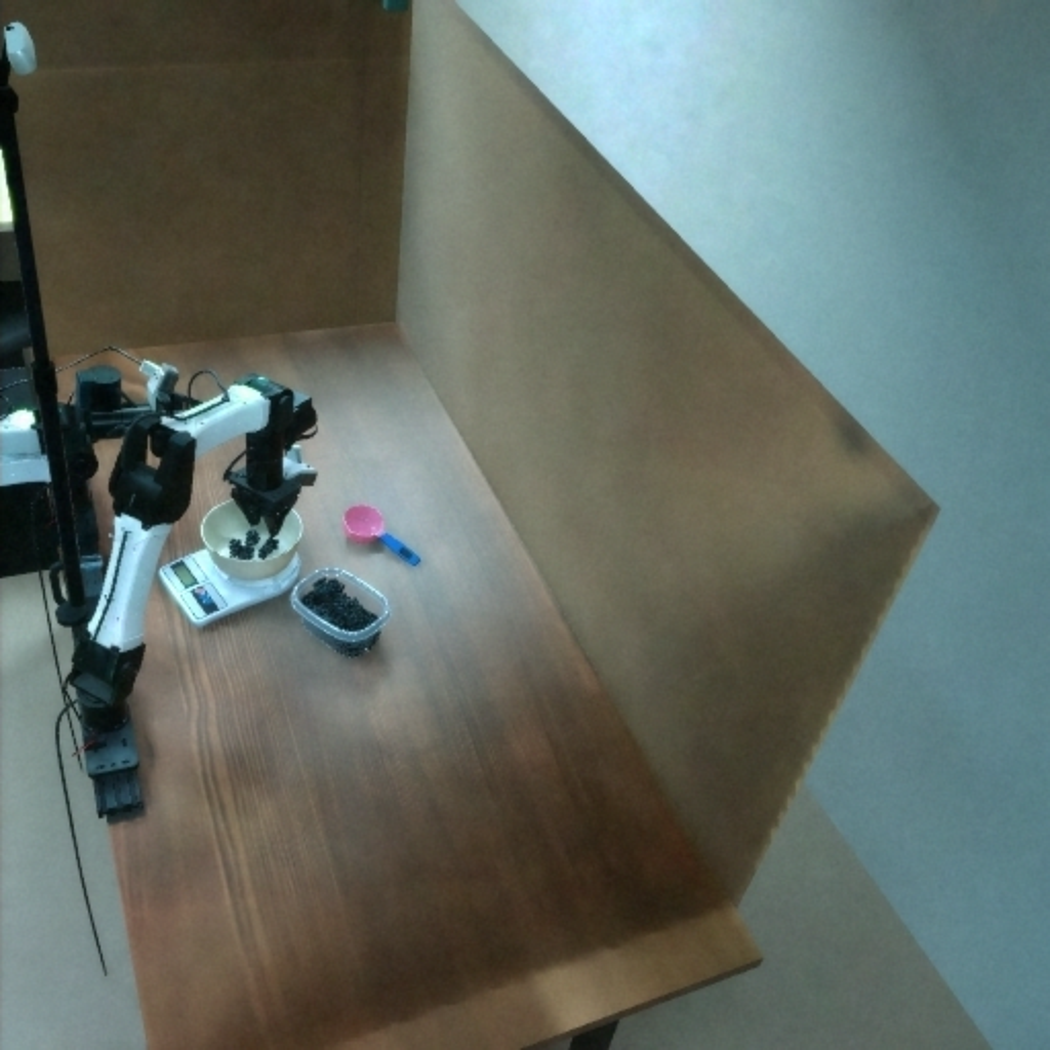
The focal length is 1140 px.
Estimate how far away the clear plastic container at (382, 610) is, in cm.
190.0
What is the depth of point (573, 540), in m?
1.938
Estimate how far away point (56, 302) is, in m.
2.342
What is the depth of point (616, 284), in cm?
165.6
